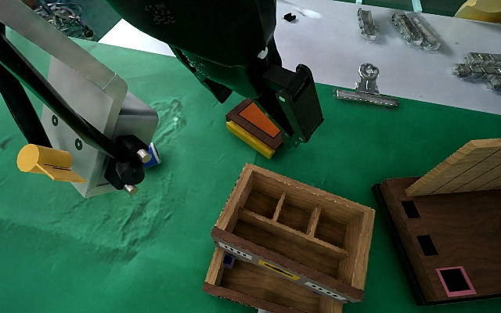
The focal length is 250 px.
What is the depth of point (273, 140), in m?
0.25
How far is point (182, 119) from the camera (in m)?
0.28
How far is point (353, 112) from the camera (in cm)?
29.6
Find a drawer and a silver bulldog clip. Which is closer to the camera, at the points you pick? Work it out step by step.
Drawer: at (248, 228), depth ≈ 18.0 cm
Silver bulldog clip: at (366, 80), depth ≈ 31.3 cm
Comparison: 18.0 < 31.3
Closer: drawer
